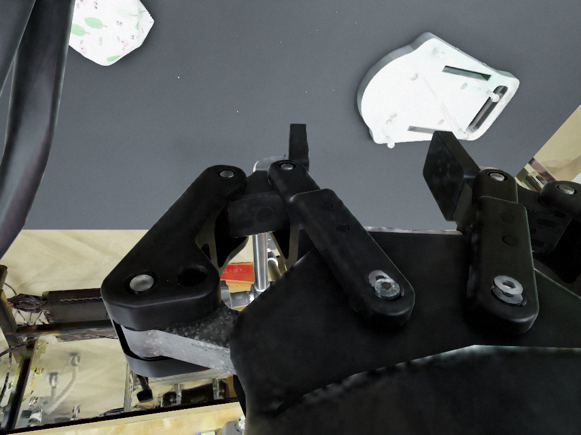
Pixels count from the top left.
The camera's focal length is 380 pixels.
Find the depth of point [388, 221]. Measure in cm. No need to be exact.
approx. 90 cm

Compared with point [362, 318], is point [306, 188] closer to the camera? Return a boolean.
false

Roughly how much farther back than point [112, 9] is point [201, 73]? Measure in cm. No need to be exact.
approx. 11 cm

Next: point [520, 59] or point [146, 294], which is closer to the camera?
point [146, 294]

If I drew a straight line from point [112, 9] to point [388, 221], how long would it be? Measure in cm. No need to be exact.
approx. 69 cm

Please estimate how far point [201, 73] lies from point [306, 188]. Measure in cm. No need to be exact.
approx. 49 cm

